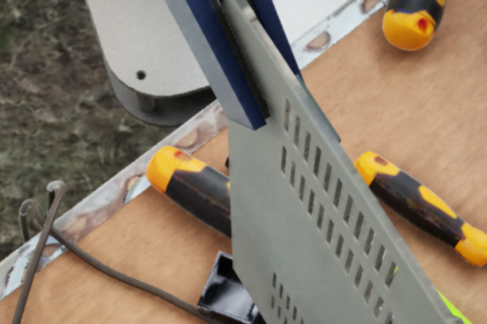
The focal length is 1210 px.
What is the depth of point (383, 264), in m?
0.295
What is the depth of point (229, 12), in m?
0.310
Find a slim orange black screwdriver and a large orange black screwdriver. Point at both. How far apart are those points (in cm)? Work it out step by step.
Slim orange black screwdriver: pixel (408, 191), depth: about 65.7 cm
Large orange black screwdriver: pixel (202, 193), depth: about 65.3 cm
Gap across the image: about 11.1 cm
Depth gap = 65.7 - 65.3 = 0.4 cm
Straight-line distance = sqrt(gap across the image^2 + depth gap^2) = sqrt(11.1^2 + 0.4^2) = 11.1 cm
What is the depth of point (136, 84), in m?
1.389
